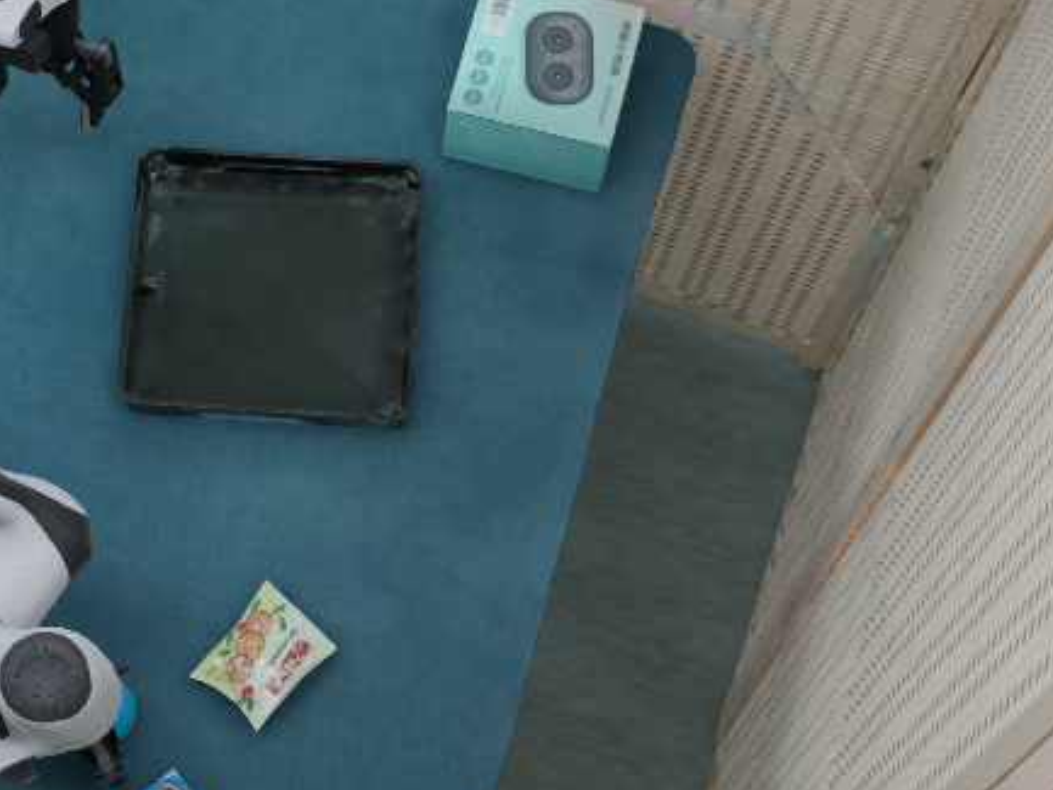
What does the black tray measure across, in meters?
Close to 0.29 m.

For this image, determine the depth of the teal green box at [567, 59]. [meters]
I'd estimate 2.42 m.

